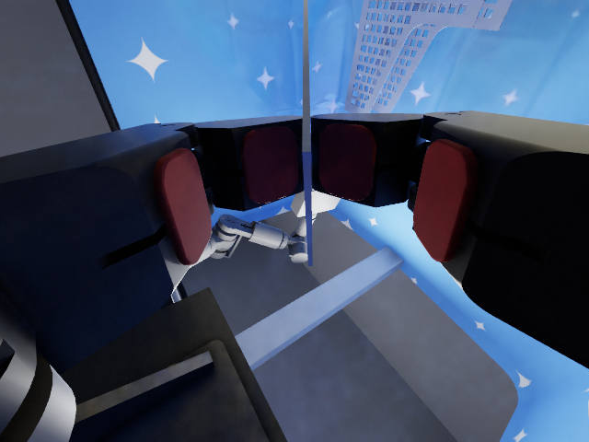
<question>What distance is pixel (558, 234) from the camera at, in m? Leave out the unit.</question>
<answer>0.046</answer>
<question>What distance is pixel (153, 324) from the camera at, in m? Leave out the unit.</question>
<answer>0.299</answer>
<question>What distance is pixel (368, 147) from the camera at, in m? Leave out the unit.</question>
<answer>0.102</answer>
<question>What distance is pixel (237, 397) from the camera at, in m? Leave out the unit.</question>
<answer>0.236</answer>
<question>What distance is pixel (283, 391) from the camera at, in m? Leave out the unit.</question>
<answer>1.708</answer>
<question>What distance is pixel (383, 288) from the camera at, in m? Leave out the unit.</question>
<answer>1.655</answer>
